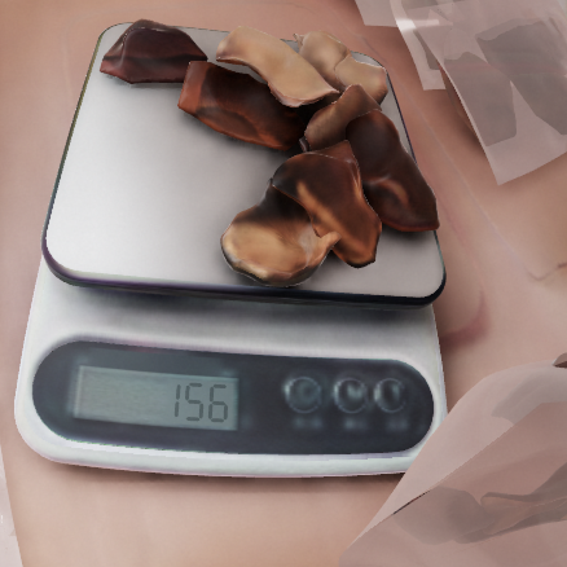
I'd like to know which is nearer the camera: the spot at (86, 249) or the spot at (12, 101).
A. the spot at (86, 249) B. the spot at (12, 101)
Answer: A.
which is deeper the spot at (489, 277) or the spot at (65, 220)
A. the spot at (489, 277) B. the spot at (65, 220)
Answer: A.
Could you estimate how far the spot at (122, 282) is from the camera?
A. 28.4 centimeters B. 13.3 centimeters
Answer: B.
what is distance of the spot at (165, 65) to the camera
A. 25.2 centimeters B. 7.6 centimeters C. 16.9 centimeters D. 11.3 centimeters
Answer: C.
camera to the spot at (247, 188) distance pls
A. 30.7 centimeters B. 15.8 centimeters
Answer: B.
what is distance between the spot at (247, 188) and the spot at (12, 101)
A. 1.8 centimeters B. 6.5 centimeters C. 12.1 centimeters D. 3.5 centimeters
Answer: C.
